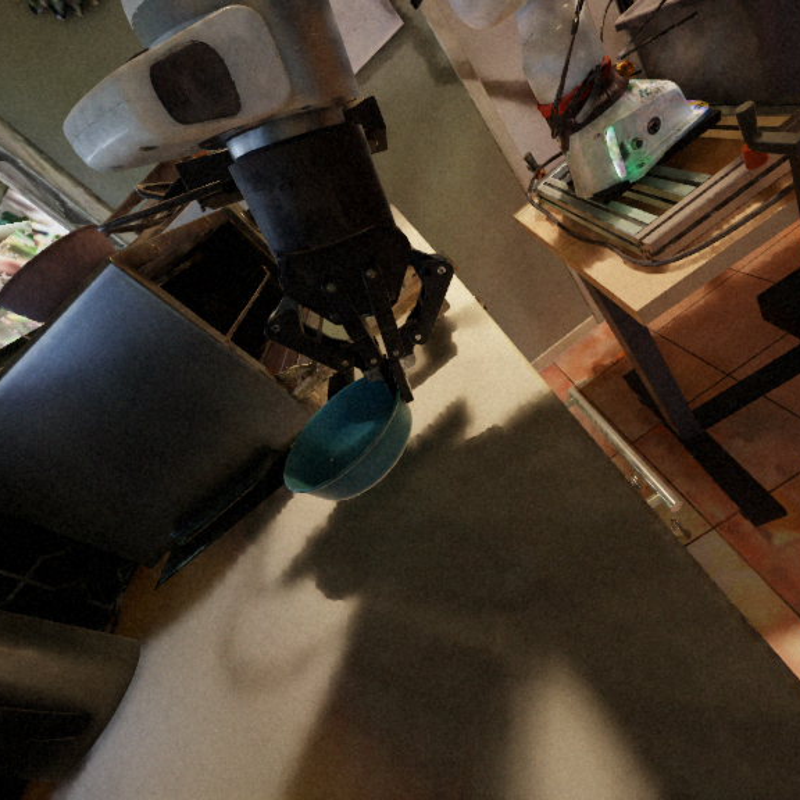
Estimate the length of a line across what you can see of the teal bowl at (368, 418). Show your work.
Real size ≈ 9.6 cm
Opposite edges: (301, 493), (399, 394)
Size in pixels = √((399 − 301)² + (493 − 394)²) = 139 px
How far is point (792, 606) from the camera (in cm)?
84.5
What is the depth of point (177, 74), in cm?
14.6
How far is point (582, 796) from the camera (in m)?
0.148
